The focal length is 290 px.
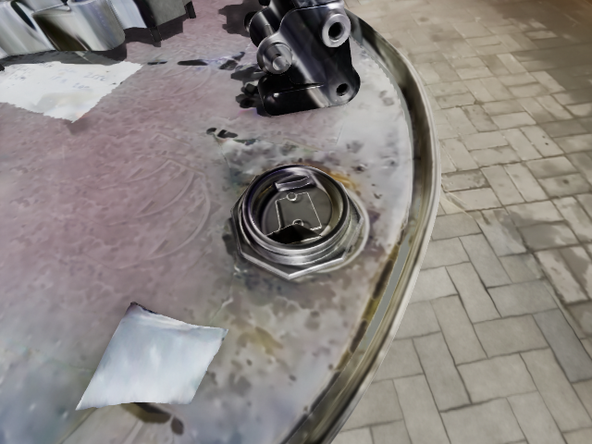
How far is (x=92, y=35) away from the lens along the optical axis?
24.9cm

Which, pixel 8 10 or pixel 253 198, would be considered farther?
pixel 8 10

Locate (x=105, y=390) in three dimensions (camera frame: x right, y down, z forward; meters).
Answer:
(-0.082, 0.073, 0.125)

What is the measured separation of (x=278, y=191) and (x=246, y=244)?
42 mm

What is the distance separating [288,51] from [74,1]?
0.192m

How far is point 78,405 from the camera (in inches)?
4.96

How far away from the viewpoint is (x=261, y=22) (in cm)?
20.6

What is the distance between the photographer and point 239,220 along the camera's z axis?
176 millimetres

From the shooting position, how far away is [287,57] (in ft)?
0.634

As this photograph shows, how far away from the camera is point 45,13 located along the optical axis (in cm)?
24.1

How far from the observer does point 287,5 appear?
7.94 inches

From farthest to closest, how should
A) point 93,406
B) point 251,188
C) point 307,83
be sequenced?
point 307,83
point 251,188
point 93,406

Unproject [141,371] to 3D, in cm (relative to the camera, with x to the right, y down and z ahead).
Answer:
(-6.7, 6.5, 12.6)

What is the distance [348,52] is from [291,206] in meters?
0.119

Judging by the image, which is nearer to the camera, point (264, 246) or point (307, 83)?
point (264, 246)

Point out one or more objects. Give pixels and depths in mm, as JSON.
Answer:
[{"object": "engine mount bracket", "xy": [310, 37], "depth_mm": 190}]

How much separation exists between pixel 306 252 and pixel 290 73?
0.132 meters

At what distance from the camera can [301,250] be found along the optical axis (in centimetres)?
15.3
